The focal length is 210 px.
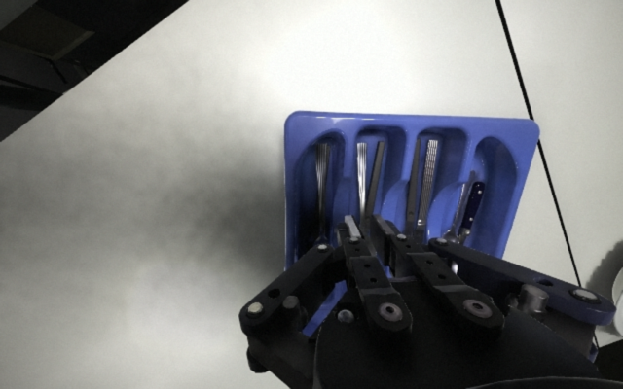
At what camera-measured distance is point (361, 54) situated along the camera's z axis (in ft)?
0.846

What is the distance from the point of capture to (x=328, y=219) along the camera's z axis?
0.310m

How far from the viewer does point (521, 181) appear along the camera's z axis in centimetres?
24.8

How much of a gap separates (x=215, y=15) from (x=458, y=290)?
33.8 centimetres

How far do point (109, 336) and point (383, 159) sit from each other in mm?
541

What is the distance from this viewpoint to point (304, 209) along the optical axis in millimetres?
306

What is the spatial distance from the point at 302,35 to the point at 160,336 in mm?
515

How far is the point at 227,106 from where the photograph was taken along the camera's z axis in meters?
0.274

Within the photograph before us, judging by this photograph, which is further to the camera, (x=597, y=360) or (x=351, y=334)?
(x=597, y=360)

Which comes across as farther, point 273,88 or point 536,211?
point 536,211

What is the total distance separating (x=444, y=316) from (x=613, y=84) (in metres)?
0.421

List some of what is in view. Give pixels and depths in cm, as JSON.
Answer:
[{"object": "utensil", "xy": [379, 160], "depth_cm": 27.7}, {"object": "silver cutlery", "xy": [322, 173], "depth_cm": 28.0}]

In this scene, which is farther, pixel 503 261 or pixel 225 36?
pixel 225 36

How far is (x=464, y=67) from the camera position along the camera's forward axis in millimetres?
261

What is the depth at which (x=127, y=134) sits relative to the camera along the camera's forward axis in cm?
28.3

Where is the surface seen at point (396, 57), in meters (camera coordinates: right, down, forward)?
(0.103, -0.165, 0.258)

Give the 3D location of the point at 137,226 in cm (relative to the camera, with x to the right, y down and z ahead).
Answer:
(-25.7, 4.7, 31.7)

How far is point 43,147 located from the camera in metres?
0.288
